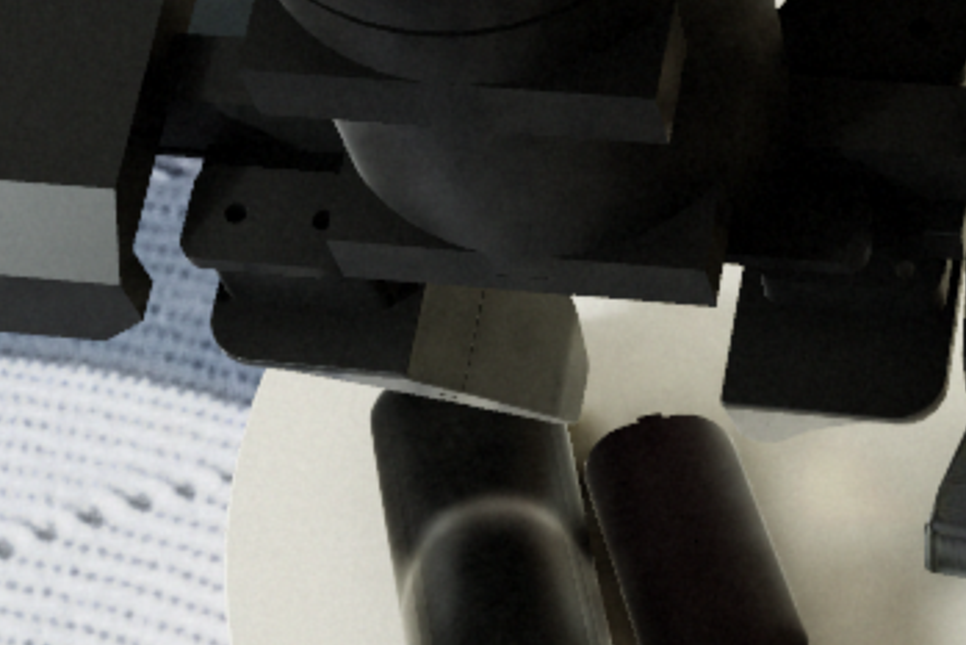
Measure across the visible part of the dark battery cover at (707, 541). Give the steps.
Real size ≈ 3.3 cm
Edge pixels: (616, 572), (765, 523)
Size in pixels = √((765 - 616)² + (572 - 523)²) = 157 px
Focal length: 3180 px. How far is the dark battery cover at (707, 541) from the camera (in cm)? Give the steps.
Distance from the camera = focal length × real size / size in pixels = 3180 × 3.3 / 157 = 66.8 cm
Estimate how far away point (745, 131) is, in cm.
38.7
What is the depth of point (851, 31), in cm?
41.3
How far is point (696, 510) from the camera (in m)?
0.660
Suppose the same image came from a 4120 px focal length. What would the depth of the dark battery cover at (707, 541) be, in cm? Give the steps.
Distance from the camera = focal length × real size / size in pixels = 4120 × 3.3 / 157 = 86.6 cm
